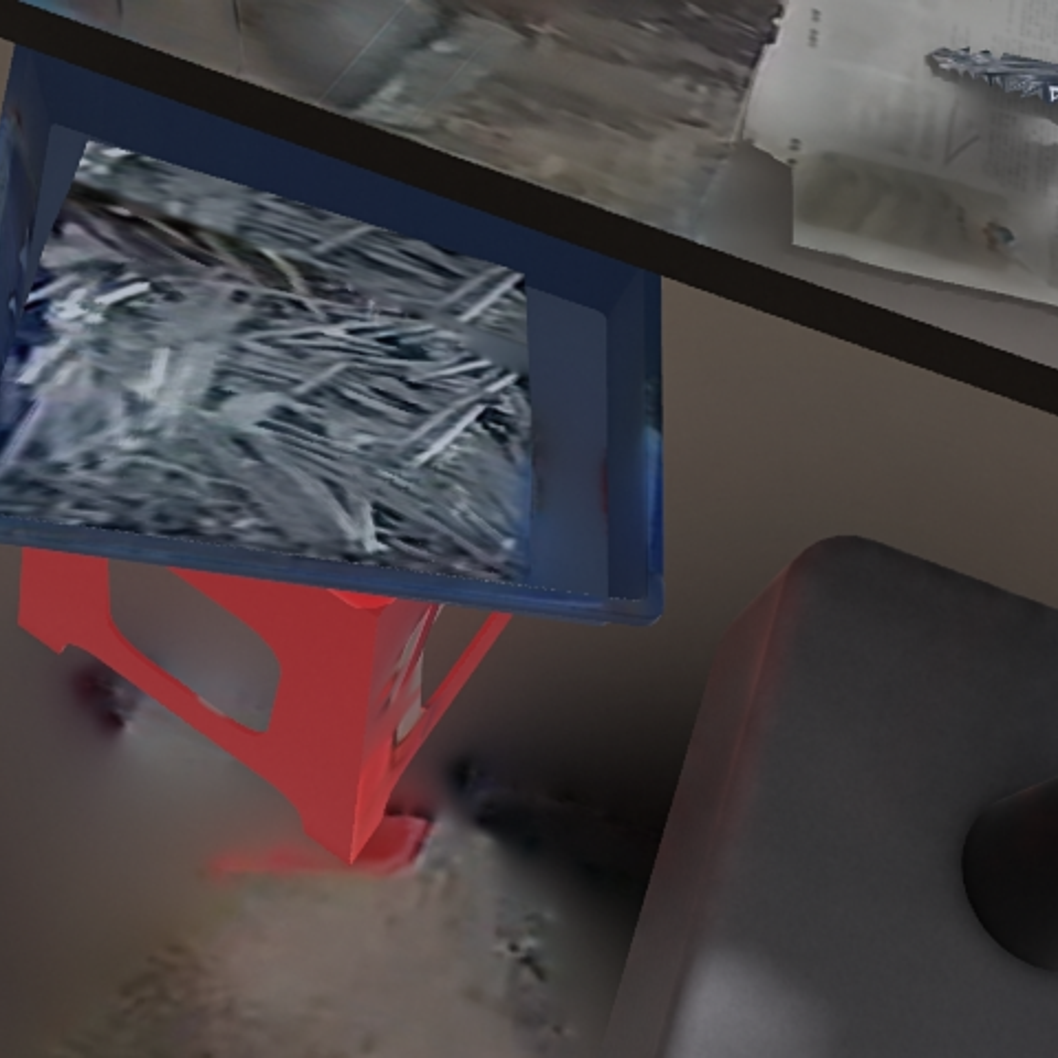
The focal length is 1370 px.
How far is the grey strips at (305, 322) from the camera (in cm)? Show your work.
Actual size ≈ 25.2 cm
Edges: (169, 270), (530, 409)
Apparent size = √((530 − 169)² + (409 − 270)²) = 387 px
Distance = focal length × actual size ÷ apparent size = 1370 × 25.2 ÷ 387 = 89.2 cm
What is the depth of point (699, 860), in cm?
104.1
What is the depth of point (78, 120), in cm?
94.4
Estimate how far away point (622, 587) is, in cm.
82.5
